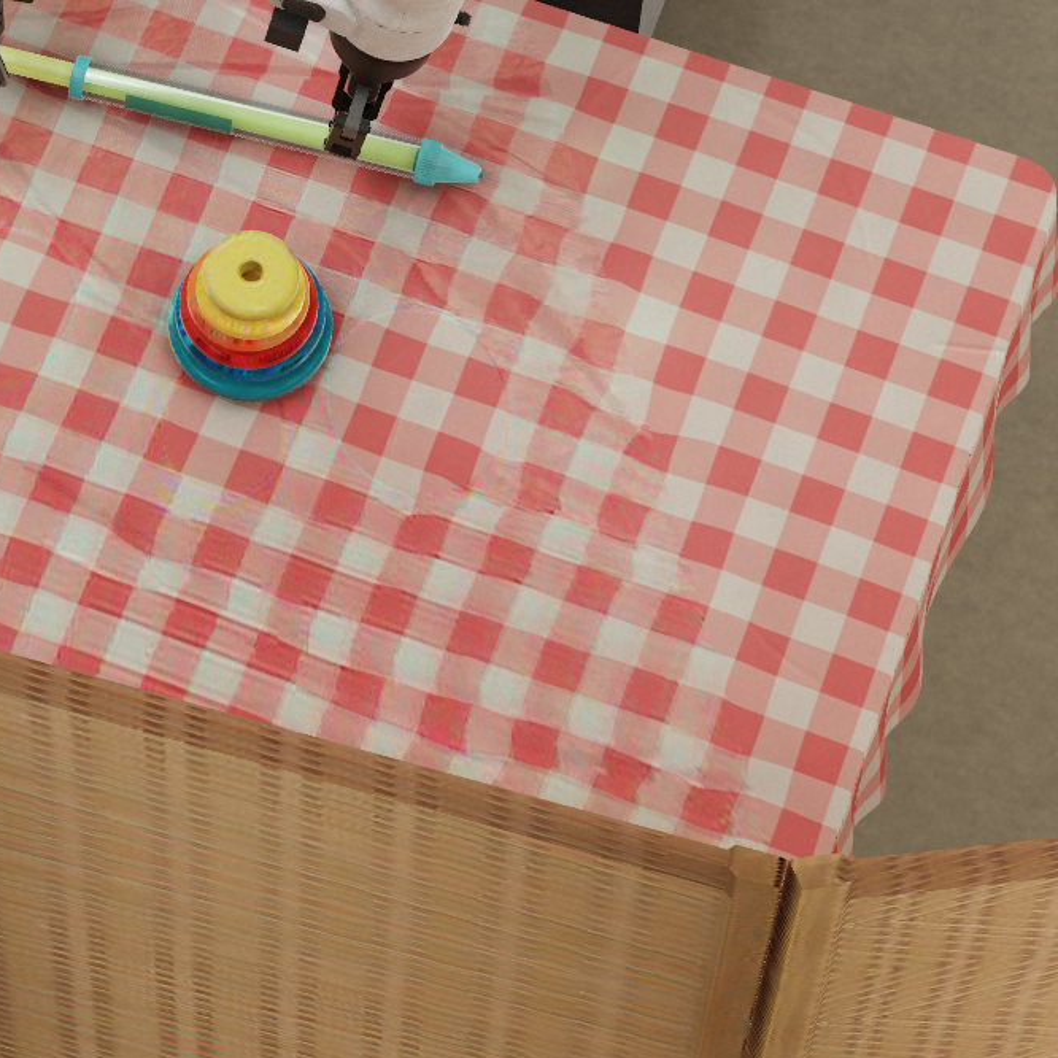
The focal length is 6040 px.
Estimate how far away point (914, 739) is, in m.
5.000
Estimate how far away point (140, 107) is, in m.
4.405
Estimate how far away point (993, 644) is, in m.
5.034
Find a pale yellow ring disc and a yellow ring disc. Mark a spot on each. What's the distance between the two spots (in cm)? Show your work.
Pale yellow ring disc: pixel (220, 283), depth ≈ 427.3 cm
Yellow ring disc: pixel (215, 315), depth ≈ 428.0 cm
Offset in the image plane ≈ 2.2 cm
Depth offset = 428.0 − 427.3 = 0.7 cm
Distance = √(offset in the image plane² + depth offset²) = √(2.2² + 0.7²) = 2.3 cm
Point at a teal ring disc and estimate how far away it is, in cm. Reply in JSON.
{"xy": [212, 378], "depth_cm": 432.5}
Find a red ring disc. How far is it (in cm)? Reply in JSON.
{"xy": [194, 335], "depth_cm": 430.7}
